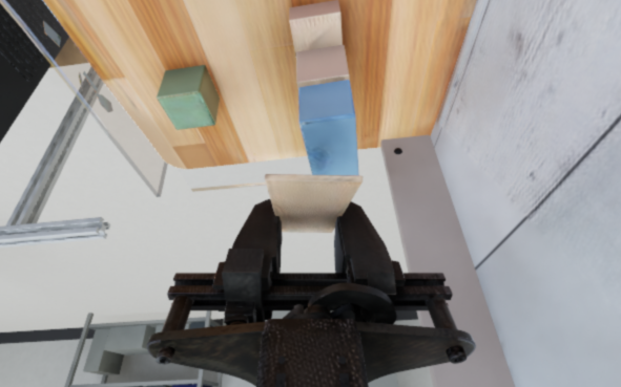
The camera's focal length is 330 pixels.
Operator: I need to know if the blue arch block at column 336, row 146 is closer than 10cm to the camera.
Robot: no
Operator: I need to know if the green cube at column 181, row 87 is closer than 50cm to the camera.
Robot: yes
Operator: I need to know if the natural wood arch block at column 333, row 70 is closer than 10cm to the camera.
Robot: no
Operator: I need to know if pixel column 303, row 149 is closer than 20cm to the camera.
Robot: no
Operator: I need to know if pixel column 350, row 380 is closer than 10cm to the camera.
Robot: yes
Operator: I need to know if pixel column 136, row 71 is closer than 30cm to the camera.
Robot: yes
